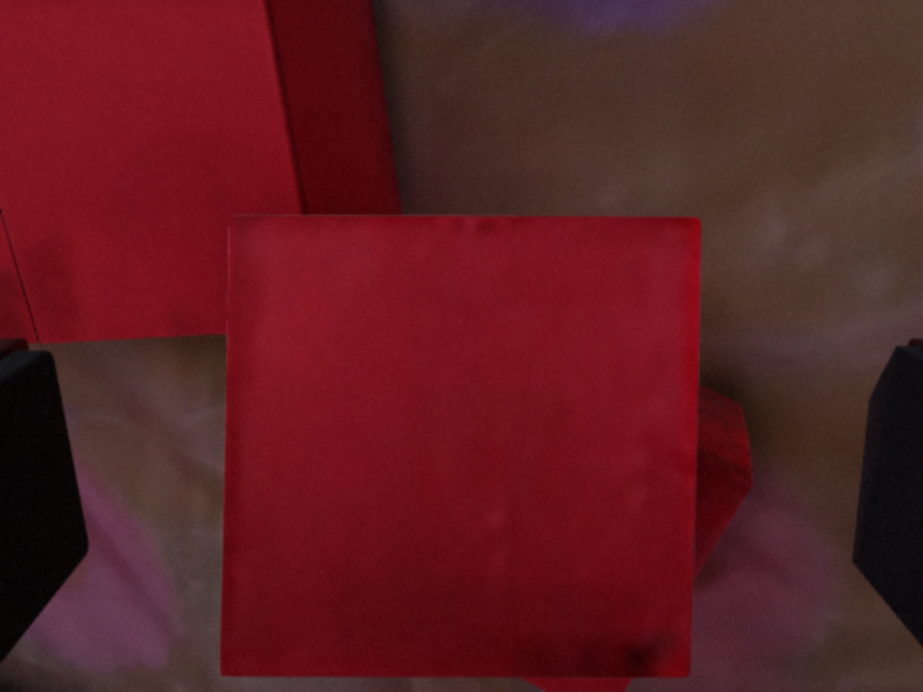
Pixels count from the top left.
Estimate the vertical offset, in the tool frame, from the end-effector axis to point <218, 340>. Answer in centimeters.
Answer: Move 3.8 centimeters down.
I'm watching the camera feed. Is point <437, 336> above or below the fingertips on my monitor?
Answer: In the picture, point <437, 336> is above the fingertips.
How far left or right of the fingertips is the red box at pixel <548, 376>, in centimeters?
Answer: About 1.2 centimeters right, I think.
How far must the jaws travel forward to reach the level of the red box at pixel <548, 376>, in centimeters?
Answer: Around 3.0 centimeters to go.
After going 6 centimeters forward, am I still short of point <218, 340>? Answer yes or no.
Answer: yes
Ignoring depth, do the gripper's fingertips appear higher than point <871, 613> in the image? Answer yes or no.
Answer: Yes.
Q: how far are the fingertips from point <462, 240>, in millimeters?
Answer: Point <462, 240> is 39 millimeters away.
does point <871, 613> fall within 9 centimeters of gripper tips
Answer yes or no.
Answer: no
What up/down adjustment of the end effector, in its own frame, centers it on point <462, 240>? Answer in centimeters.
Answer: The gripper should go 1.5 centimeters up.
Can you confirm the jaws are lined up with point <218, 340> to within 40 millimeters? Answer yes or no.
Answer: no
